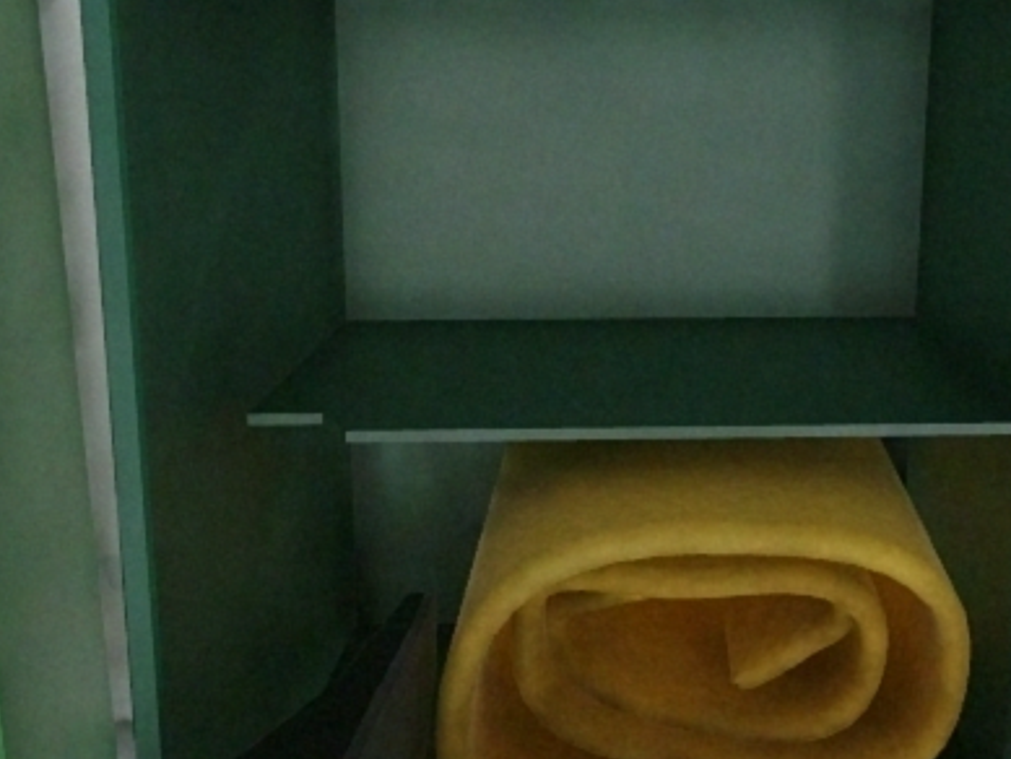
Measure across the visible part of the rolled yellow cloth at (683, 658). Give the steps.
Physical size ≈ 6.8 cm
Edge pixels: (447, 658), (968, 658)
Apparent size = 968 - 447 = 521 px
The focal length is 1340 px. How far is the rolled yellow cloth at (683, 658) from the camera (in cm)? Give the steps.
Distance = focal length × physical size / apparent size = 1340 × 6.8 / 521 = 17.5 cm
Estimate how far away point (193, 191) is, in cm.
17.6
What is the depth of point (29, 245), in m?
0.226
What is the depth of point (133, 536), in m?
0.164
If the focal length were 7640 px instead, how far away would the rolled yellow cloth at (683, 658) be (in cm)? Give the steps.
Distance = focal length × physical size / apparent size = 7640 × 6.8 / 521 = 99.7 cm
